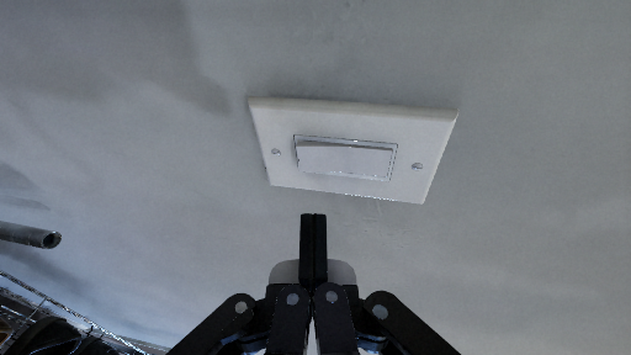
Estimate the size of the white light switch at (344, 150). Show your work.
Physical size ~ 12.0 cm
Endpoints: (260, 145), (442, 156)
Size in the image = sqrt((442 - 260)**2 + (156 - 145)**2) = 182 px
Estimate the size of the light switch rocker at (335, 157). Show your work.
Physical size ~ 6.1 cm
Endpoints: (297, 155), (389, 161)
Size in the image = sqrt((389 - 297)**2 + (161 - 155)**2) = 92 px
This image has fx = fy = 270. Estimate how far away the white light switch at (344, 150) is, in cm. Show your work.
Distance from the camera = focal length * physical size / size in the image = 270 * 12.0 / 182 = 17.8 cm
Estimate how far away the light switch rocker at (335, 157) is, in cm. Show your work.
Distance from the camera = focal length * physical size / size in the image = 270 * 6.1 / 92 = 17.9 cm
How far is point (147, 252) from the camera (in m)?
0.410
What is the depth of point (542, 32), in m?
0.116
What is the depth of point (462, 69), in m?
0.133
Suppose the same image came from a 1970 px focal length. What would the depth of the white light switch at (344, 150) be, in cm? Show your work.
Distance from the camera = focal length * physical size / size in the image = 1970 * 12.0 / 182 = 129.9 cm
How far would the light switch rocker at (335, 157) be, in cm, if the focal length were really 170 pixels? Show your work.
Distance from the camera = focal length * physical size / size in the image = 170 * 6.1 / 92 = 11.3 cm
